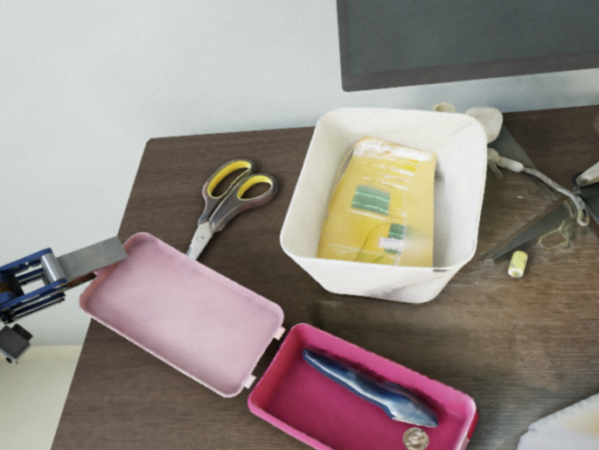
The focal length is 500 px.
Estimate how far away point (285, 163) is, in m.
0.60
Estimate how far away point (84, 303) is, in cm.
44.0
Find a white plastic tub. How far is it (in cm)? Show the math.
Pixel: (324, 163)
Edge pixels: (371, 296), (395, 108)
Apparent size = sqrt((395 - 371)^2 + (296 - 108)^2) = 190 px
Actual size ≈ 18.7 cm
Depth = focal length * actual size / apparent size = 500 * 18.7 / 190 = 49.2 cm
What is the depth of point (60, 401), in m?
1.30
